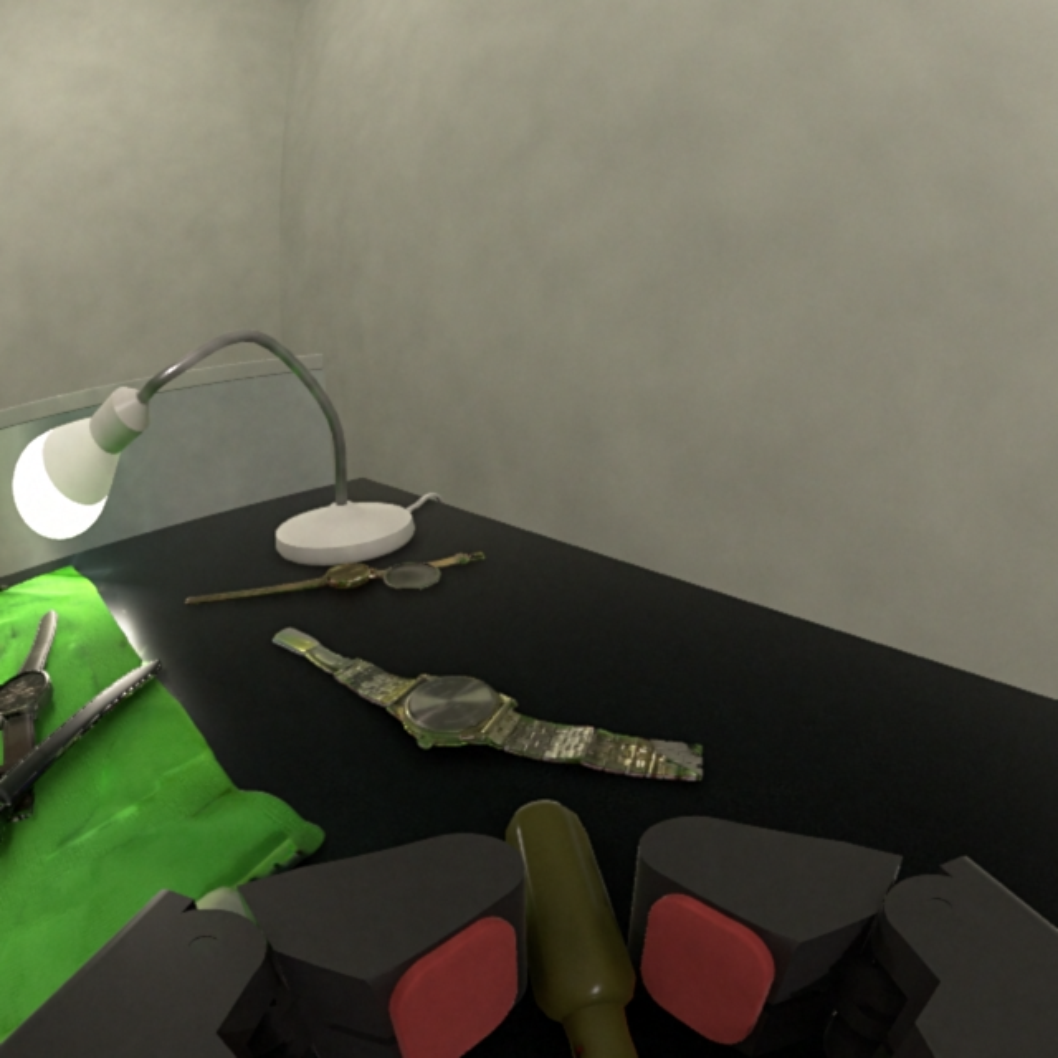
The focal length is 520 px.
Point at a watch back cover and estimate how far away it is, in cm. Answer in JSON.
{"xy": [410, 576], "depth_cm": 34.4}
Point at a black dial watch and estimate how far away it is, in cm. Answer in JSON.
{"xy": [27, 781], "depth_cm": 12.1}
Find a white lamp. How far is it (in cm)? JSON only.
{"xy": [83, 452], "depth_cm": 27.3}
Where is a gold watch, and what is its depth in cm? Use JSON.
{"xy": [343, 576], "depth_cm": 33.4}
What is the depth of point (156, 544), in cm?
41.1
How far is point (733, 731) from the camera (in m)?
0.195
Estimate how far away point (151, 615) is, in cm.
28.3
